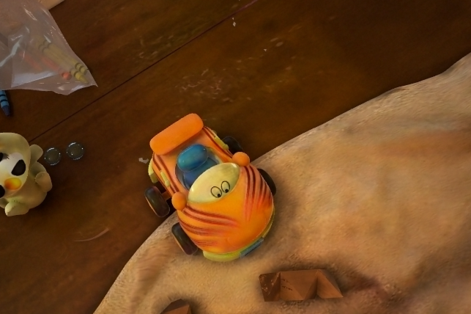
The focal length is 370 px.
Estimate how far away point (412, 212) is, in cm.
32.7
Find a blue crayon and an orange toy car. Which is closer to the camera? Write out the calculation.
Blue crayon: pixel (6, 105), depth: about 39.8 cm
Orange toy car: pixel (217, 175), depth: about 28.6 cm
Depths: 28.6 < 39.8
Answer: orange toy car
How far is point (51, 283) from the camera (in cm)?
33.2
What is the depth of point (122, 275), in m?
0.30
